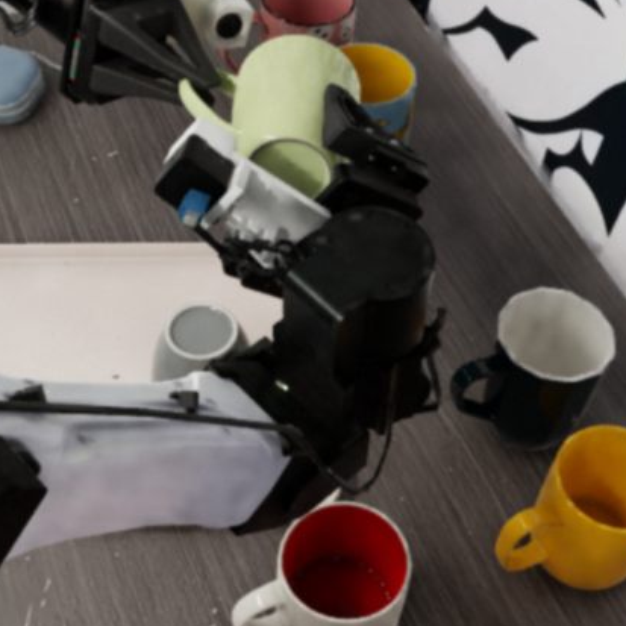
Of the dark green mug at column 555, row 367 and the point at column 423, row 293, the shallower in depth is the point at column 423, row 293.
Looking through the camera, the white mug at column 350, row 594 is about 73.7 cm away.
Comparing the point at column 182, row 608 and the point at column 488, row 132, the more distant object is the point at column 488, row 132.
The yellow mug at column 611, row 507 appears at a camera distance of 78.8 cm.
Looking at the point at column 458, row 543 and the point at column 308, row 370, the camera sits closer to the point at column 308, row 370.
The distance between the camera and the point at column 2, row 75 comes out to 101.8 cm.
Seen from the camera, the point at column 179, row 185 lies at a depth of 56.8 cm.
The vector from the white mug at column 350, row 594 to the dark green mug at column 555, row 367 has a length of 24.5 cm.
